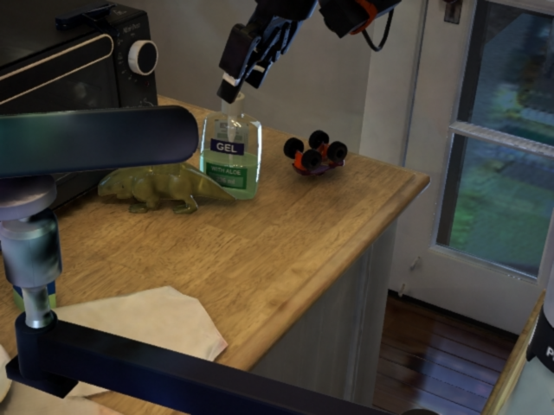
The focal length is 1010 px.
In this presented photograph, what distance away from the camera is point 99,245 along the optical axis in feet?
3.751

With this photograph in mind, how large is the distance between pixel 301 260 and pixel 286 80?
1.491m

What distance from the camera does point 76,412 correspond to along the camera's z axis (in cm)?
89.8

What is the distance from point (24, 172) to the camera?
45.0cm

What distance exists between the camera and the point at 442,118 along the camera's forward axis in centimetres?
240.6

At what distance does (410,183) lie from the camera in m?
1.331

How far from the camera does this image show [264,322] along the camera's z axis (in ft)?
3.403

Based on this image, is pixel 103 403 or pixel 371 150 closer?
pixel 103 403

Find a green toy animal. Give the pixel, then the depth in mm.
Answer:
(160, 183), 1201 mm

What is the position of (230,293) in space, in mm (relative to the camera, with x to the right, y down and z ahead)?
(-50, 92, 1078)

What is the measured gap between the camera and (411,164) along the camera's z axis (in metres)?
2.501

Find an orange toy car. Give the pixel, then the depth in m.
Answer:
[324,162], 1.310 m

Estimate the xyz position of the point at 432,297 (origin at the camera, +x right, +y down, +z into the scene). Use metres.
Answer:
(0.406, 0.236, 2.632)

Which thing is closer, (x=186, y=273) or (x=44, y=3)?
(x=186, y=273)

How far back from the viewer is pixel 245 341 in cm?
100.6

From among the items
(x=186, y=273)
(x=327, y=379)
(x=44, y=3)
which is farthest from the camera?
(x=327, y=379)

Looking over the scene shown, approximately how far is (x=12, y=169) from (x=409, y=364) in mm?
2099

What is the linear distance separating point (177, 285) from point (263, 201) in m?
0.217

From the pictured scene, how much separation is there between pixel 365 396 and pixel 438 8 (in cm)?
110.8

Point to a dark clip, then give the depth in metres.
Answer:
(101, 9), 1.147 metres
